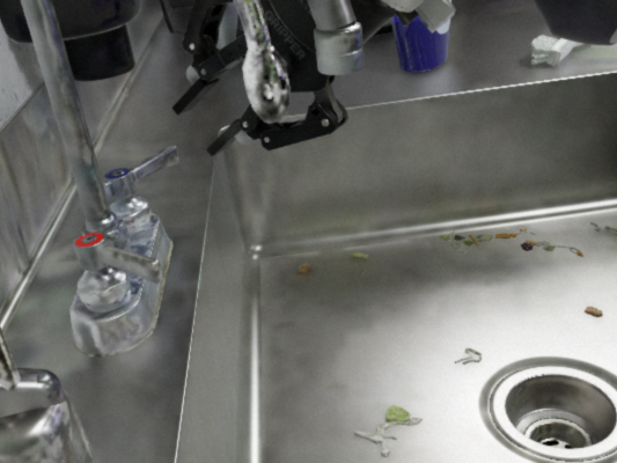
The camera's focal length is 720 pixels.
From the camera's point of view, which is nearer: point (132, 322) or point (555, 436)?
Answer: point (132, 322)
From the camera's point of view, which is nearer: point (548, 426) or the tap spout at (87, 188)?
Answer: the tap spout at (87, 188)
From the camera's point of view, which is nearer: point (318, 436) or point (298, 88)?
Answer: point (298, 88)
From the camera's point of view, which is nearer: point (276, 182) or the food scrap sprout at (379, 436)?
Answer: the food scrap sprout at (379, 436)
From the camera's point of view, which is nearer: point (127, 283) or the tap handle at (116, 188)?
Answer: point (127, 283)
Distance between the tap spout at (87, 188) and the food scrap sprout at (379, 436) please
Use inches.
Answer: 11.9 inches
